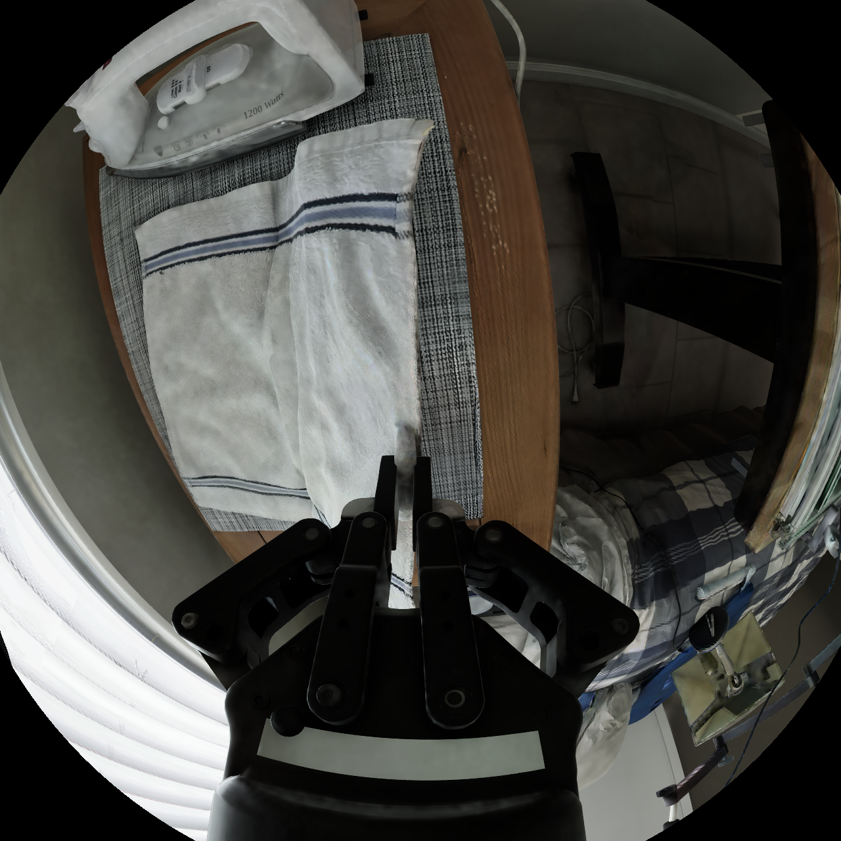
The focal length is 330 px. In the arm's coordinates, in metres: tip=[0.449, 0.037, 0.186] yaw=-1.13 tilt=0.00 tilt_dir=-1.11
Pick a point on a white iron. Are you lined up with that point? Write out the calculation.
White iron: at (222, 119)
Where the gripper would land: (412, 377)
Error right in the image: about -0.123 m
Error up in the image: about 0.206 m
Image right, in the arm's axes = (cos(yaw), sin(yaw)) = (cos(-1.13), sin(-1.13)) = (0.427, -0.904)
Image up, in the arm's axes = (-sin(yaw), cos(yaw)) = (0.904, 0.427)
Move = error right * image right + error up * image up = -0.123 * (0.427, -0.904) + 0.206 * (0.904, 0.427) = (0.134, 0.199) m
Goal = tip + move = (0.449, 0.037) + (0.134, 0.199) = (0.583, 0.236) m
Distance to move = sqrt(0.134^2 + 0.199^2) = 0.240 m
Lined up (within 0.02 m)? 0.240 >= 0.02, so no
